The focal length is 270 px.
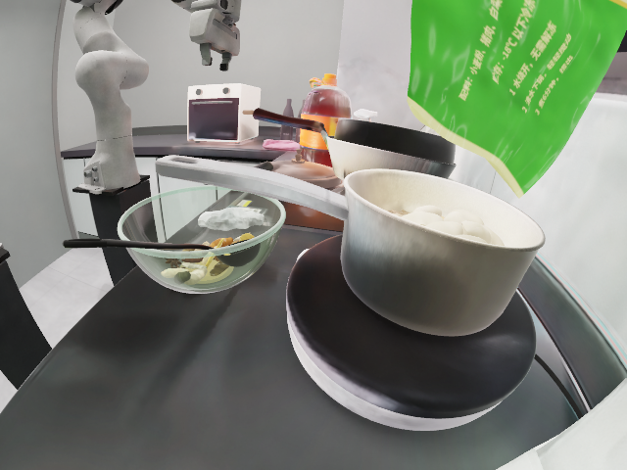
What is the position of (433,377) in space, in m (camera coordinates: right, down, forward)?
(0.081, 0.096, 0.153)

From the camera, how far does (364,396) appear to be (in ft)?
0.50

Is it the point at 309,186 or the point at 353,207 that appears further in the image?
the point at 309,186

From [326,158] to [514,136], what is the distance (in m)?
0.76

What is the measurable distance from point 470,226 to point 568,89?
14.0 cm

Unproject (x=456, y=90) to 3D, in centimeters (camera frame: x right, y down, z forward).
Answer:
(8.3, -8.4, 12.7)

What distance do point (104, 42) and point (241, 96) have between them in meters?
0.82

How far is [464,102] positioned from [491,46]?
4.0 cm

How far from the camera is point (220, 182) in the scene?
207mm

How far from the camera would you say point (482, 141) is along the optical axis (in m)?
0.15

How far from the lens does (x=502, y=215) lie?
246 millimetres

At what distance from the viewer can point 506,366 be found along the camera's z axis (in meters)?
0.15

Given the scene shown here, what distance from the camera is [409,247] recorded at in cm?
16.1

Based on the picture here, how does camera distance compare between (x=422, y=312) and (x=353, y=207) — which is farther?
(x=353, y=207)

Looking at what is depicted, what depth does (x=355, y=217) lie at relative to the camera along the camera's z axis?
0.656 feet

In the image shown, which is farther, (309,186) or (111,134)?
(111,134)

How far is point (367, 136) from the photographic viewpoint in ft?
1.51
